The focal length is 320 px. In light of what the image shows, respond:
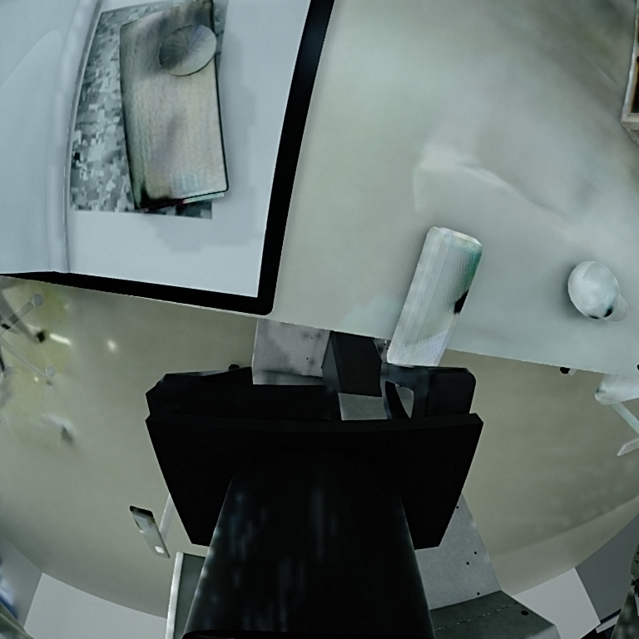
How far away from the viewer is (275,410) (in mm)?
96

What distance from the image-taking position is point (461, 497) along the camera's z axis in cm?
37.5

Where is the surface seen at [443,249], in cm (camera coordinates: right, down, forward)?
(9.1, -5.1, 21.6)

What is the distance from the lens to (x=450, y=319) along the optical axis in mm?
241

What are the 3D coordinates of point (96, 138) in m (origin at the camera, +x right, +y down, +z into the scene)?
(-0.179, -0.145, 0.181)

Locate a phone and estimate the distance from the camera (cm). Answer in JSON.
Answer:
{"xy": [153, 92], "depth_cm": 16.5}

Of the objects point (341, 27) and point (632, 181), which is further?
point (632, 181)

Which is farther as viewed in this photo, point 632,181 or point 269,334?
point 269,334

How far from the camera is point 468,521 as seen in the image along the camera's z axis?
0.34m

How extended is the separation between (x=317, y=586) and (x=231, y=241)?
0.23 metres

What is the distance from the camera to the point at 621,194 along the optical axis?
22.4 centimetres

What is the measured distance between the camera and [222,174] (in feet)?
0.65

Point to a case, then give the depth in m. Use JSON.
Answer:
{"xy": [452, 250], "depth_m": 0.215}

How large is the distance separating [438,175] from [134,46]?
0.852 ft

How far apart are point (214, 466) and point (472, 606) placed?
1.169ft

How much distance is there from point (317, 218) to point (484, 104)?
0.17 meters

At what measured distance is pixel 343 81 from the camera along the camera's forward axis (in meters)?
0.19

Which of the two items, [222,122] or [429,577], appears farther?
[429,577]

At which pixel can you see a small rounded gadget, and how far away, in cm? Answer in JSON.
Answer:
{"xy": [584, 285], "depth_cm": 23.3}

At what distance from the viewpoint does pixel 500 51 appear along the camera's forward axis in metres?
0.17
